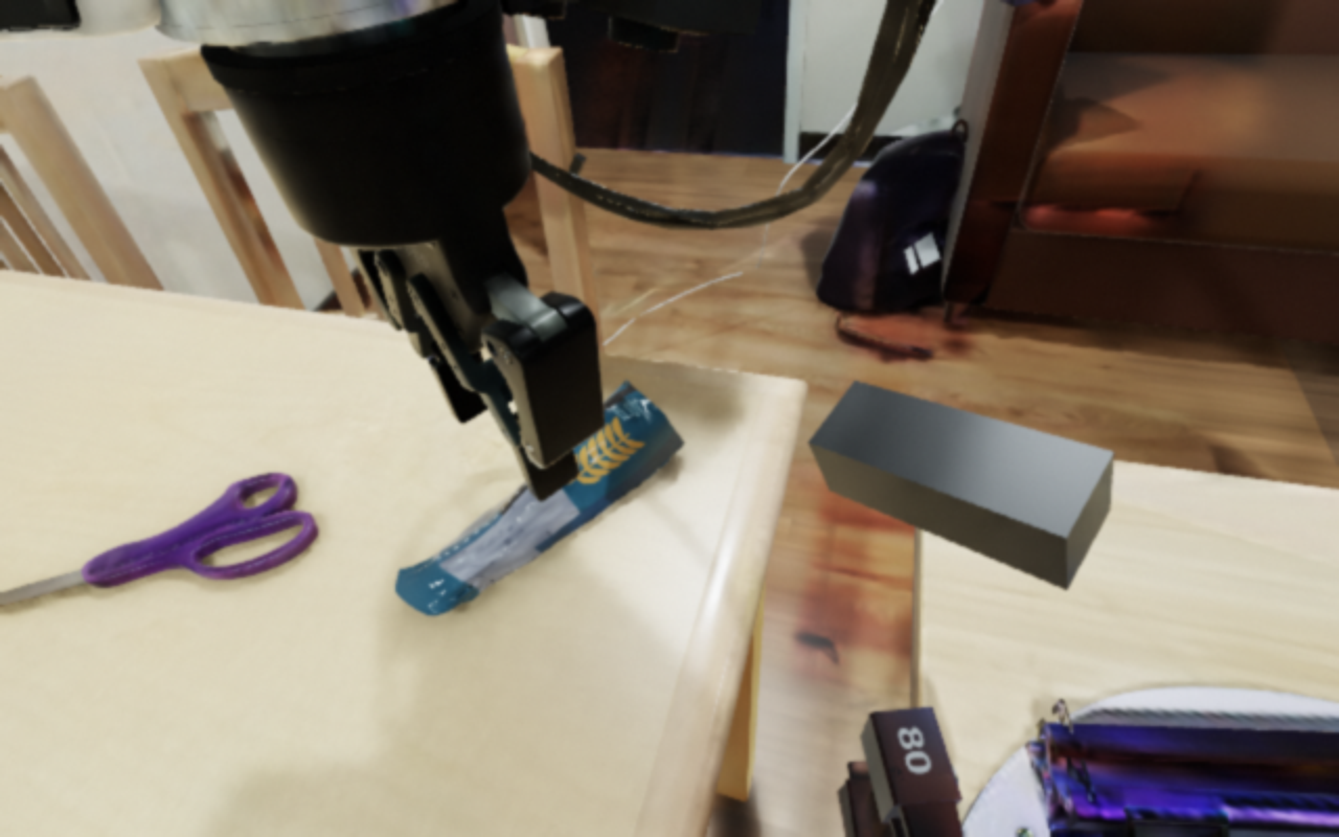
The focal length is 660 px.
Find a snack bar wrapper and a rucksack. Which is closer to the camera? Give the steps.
Snack bar wrapper: at (492, 543), depth ≈ 32.1 cm
Rucksack: at (921, 181), depth ≈ 150.0 cm
Comparison: 32.1 < 150.0
Closer to the camera: snack bar wrapper
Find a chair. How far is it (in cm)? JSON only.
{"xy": [84, 212], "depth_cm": 74.0}
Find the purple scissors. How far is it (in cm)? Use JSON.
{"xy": [264, 519], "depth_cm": 35.8}
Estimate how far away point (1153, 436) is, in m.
1.315
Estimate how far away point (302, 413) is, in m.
0.429
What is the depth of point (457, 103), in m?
0.168
